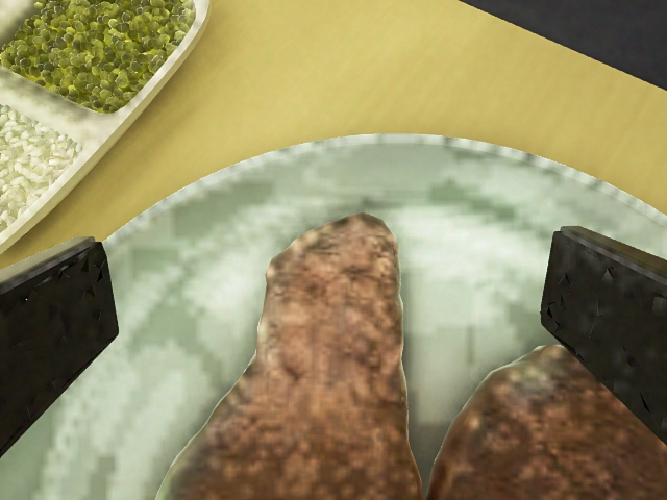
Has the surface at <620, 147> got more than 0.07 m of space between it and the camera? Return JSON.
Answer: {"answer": true}
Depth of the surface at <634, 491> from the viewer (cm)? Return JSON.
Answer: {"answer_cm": 9.9}
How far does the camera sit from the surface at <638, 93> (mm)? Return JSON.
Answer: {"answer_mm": 170}
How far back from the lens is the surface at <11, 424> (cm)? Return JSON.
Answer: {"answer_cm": 6.2}
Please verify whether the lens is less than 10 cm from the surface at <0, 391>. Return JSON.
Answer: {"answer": true}
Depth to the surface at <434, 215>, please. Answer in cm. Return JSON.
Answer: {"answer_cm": 13.7}
